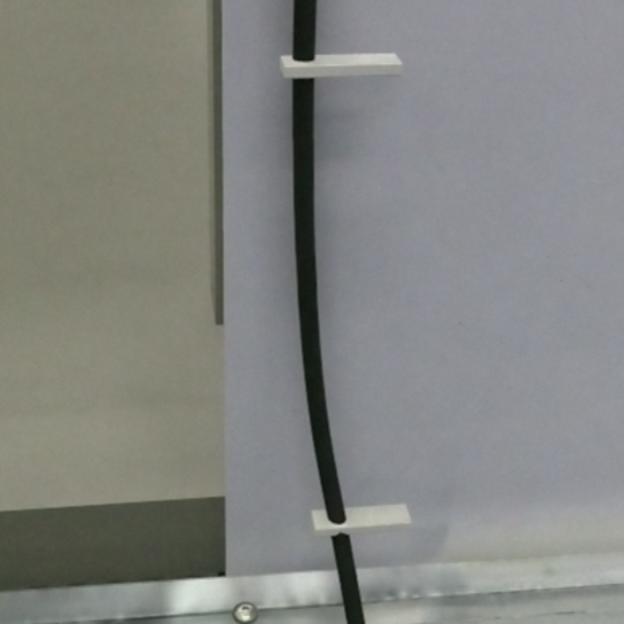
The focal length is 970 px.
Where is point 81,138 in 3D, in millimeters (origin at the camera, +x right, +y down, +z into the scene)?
(-174, -131, 718)

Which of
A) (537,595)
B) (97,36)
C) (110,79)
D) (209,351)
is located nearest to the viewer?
(537,595)

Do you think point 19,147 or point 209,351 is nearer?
point 209,351

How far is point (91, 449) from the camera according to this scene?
0.418 meters

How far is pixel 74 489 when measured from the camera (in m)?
0.396

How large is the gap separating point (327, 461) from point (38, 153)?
461mm

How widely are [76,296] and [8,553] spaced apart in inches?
6.67

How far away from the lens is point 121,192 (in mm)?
641

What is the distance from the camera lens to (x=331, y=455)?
313mm

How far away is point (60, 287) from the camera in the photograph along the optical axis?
533mm

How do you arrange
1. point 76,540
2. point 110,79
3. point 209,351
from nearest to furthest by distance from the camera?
point 76,540
point 209,351
point 110,79

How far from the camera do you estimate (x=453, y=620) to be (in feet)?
1.200

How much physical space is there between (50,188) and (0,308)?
0.155m

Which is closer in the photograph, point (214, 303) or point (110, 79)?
point (214, 303)

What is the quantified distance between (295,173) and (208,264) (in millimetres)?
294

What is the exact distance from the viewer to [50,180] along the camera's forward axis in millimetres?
653

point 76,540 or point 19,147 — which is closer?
point 76,540

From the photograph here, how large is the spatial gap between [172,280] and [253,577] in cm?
22.7

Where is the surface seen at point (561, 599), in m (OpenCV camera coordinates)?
(0.094, 0.109, 0.374)

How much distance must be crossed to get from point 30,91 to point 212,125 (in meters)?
0.405

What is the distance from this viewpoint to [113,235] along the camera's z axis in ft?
1.931

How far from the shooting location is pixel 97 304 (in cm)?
51.9

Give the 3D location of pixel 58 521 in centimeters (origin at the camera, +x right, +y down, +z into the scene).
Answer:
(-10.4, 8.6, 39.1)
